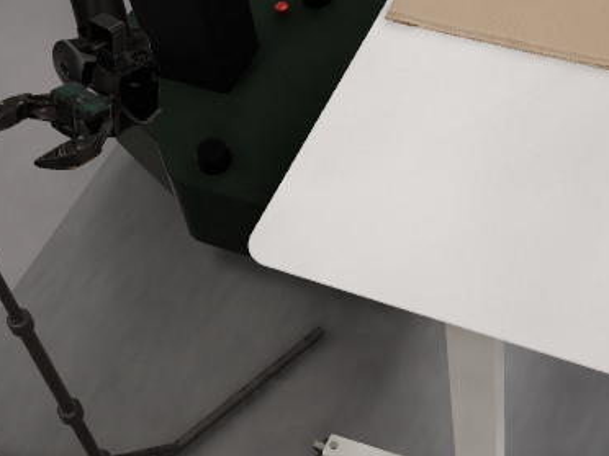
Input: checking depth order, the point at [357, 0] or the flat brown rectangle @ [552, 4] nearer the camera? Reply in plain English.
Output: The flat brown rectangle @ [552, 4], I think.
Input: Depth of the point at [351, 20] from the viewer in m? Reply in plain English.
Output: Its depth is about 2.50 m.
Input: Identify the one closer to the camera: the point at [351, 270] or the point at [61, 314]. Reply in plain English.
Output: It's the point at [351, 270].
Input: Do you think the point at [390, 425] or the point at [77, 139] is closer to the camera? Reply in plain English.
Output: I'd say the point at [77, 139].
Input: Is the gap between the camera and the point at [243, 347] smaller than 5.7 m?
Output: Yes.
